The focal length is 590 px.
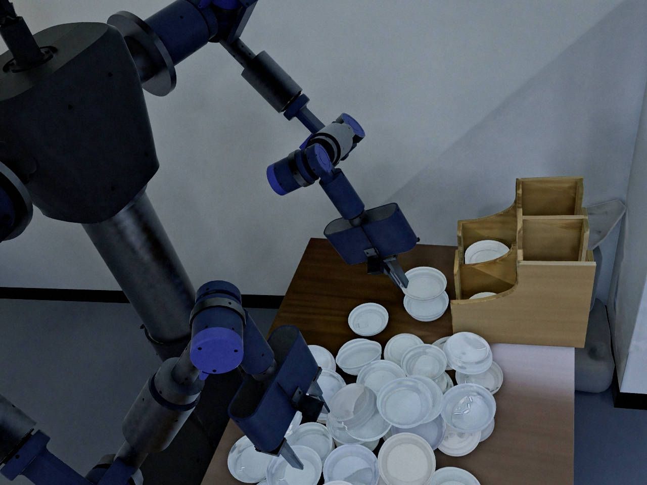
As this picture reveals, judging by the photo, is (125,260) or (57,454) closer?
(125,260)

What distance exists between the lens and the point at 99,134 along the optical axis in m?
0.994

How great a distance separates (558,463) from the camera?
36.39 inches

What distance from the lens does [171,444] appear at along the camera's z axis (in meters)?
1.834

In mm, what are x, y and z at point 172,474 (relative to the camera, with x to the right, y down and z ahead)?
(-448, 689, 1758)

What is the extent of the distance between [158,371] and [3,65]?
0.598 m

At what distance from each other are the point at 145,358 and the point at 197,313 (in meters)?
2.125

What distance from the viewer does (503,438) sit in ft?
3.189

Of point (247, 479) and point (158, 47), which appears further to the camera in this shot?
point (158, 47)

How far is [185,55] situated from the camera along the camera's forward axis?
1202mm

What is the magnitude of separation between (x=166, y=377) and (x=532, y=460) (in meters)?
0.589

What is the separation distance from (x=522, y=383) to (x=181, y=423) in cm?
59.8

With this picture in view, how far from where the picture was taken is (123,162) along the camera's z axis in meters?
1.053

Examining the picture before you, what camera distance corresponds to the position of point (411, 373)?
3.475ft

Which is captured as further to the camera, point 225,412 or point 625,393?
point 625,393

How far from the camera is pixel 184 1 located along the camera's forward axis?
1192 mm

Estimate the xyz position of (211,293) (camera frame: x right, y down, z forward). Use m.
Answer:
(-0.136, 0.061, 0.715)
